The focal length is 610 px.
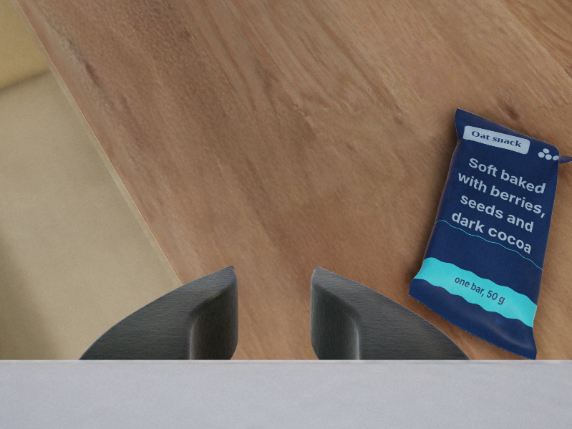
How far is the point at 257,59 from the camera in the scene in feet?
1.08

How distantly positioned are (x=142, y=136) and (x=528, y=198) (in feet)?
0.62

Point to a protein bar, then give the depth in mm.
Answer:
(481, 212), 287 mm

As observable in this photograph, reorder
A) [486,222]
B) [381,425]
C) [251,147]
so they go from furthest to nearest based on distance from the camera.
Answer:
[251,147], [486,222], [381,425]

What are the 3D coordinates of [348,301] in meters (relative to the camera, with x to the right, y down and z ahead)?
(0.015, 0.021, 0.146)

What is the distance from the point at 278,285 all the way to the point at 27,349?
24.6cm

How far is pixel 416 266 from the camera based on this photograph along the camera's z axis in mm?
290

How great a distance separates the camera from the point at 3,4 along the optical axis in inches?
17.64

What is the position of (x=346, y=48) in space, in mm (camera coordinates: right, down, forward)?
(34, -92, 340)

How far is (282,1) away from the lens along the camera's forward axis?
34.8 cm

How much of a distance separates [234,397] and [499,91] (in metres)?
0.31

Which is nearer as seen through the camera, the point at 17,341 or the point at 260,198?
the point at 260,198

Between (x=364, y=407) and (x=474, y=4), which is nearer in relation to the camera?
(x=364, y=407)

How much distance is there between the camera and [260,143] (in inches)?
12.09

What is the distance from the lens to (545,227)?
0.949 feet

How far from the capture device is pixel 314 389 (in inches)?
3.00

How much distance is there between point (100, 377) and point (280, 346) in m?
0.19

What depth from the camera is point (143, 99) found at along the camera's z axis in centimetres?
30.9
